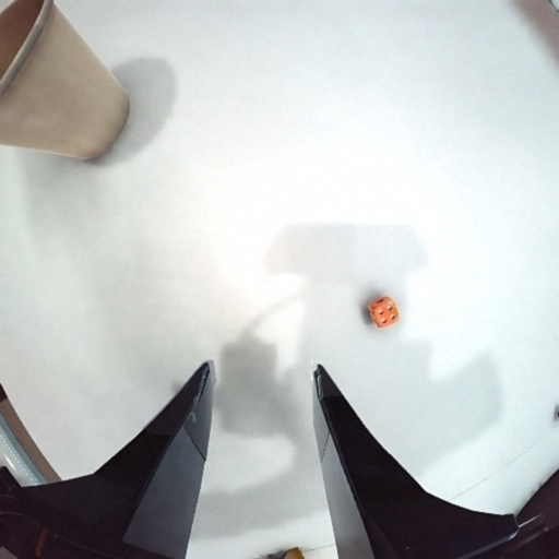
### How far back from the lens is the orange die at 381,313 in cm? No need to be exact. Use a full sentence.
The depth at the orange die at 381,313 is 13 cm.

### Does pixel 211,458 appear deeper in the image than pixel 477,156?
Yes.

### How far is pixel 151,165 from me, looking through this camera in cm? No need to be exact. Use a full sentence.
Looking through the camera, pixel 151,165 is about 14 cm away.

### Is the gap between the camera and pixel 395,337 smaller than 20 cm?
Yes.

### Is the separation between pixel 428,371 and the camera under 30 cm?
Yes.

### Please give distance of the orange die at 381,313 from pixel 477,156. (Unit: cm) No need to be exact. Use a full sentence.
The segment joining the orange die at 381,313 and pixel 477,156 has a length of 11 cm.

